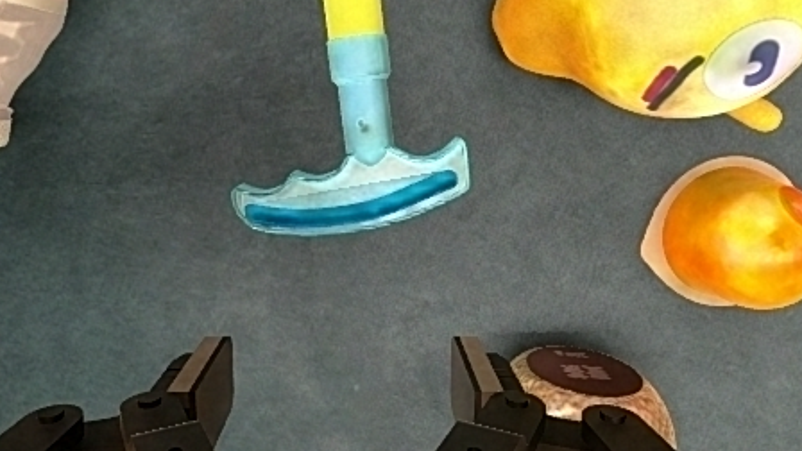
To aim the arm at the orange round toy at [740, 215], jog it 0.198 m to the right and 0.016 m up.
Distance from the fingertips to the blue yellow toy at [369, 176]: 0.059 m.
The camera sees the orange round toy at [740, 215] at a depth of 0.324 m.
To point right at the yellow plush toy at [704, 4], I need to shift 0.141 m to the right and 0.113 m up.
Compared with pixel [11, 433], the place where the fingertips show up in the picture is higher.
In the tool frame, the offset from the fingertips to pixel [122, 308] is 0.137 m to the left, 0.047 m down and 0.189 m forward.
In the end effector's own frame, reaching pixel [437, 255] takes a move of 0.049 m to the right, 0.016 m down and 0.191 m forward.
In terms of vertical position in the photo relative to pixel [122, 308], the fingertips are further down.
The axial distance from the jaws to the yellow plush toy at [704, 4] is 0.088 m.
